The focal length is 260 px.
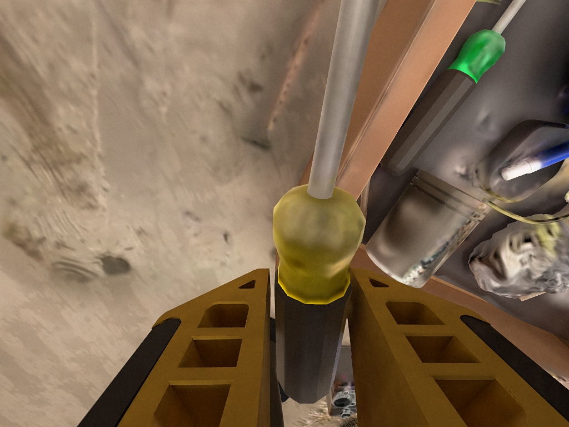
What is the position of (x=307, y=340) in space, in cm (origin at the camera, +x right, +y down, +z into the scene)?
(0.7, 3.7, 7.6)

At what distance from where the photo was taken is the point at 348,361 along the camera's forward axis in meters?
0.336

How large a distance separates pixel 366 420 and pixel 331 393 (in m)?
0.308

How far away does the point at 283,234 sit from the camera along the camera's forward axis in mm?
61

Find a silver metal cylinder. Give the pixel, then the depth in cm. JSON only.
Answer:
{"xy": [410, 256], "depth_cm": 19.0}

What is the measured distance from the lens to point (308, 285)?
0.066 meters

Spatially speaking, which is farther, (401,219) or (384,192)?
(384,192)

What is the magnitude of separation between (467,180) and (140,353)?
256 mm

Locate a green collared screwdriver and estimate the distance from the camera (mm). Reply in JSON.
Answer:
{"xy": [489, 43], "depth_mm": 159}

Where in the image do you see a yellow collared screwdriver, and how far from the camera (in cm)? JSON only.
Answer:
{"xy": [303, 231], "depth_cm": 5.8}

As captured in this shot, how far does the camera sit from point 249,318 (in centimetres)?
6.1

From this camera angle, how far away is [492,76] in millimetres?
185

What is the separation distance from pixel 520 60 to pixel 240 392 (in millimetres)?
262

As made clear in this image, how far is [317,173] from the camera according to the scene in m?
0.058

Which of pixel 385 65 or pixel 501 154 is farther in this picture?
pixel 501 154

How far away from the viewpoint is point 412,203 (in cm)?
19.0

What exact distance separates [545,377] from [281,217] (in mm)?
56

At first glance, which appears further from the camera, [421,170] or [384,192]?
[384,192]

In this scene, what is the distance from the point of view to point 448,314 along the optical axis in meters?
0.062

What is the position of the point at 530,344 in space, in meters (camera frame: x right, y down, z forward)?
(0.251, 0.133, 0.262)
